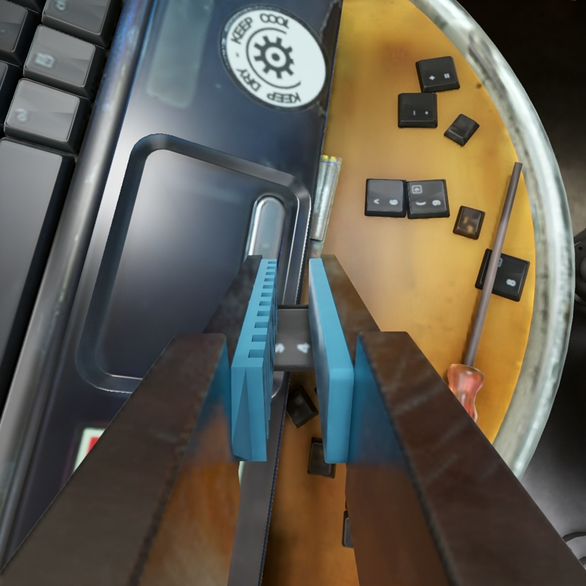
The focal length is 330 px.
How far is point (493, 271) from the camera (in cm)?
13.0
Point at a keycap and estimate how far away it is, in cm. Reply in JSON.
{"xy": [430, 197], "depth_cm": 14.4}
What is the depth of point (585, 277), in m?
0.406
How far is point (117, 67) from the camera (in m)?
0.104
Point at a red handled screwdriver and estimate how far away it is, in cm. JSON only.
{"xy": [462, 387], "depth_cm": 12.0}
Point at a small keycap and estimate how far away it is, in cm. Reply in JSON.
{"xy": [466, 127], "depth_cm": 15.0}
